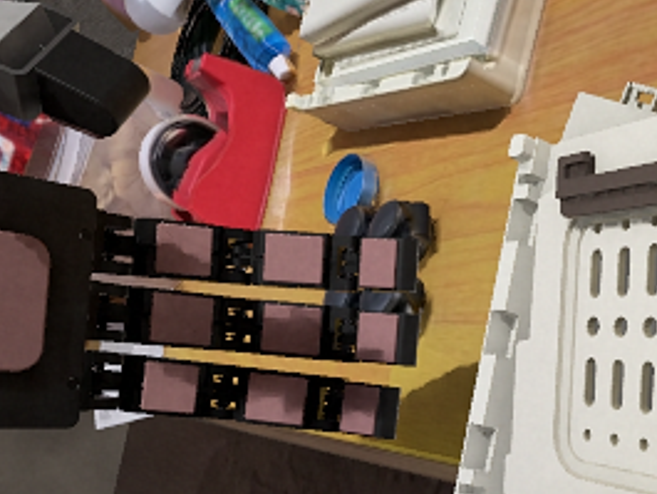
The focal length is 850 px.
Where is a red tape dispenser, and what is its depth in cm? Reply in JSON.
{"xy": [241, 110], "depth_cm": 79.4}
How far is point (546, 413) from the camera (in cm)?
41.7
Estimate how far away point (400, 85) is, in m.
0.576
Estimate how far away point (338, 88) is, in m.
0.645
